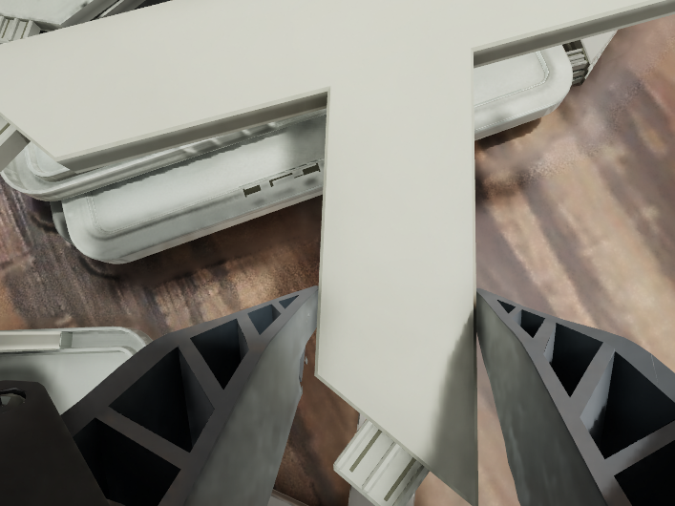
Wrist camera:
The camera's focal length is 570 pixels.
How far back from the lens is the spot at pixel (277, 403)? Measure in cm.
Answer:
8.8 centimetres
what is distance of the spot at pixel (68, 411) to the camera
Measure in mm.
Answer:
68 millimetres
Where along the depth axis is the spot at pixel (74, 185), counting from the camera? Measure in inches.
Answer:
10.8 inches
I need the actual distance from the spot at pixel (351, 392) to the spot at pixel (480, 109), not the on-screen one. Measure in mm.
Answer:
207 millimetres
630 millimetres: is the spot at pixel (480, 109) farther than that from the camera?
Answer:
no
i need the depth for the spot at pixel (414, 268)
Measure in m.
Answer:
0.114 metres
